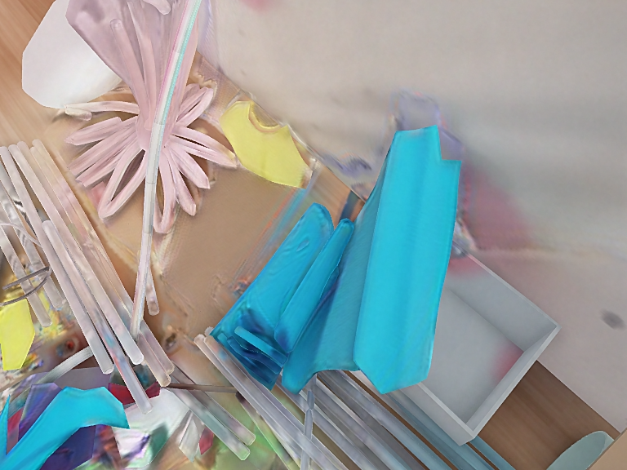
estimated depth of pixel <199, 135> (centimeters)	39.9
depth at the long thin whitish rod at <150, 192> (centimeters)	24.5
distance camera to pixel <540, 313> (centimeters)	28.3
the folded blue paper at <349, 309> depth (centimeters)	25.5
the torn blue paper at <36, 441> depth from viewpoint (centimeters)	24.4
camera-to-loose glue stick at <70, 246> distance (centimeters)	32.5
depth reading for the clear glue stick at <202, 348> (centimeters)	28.8
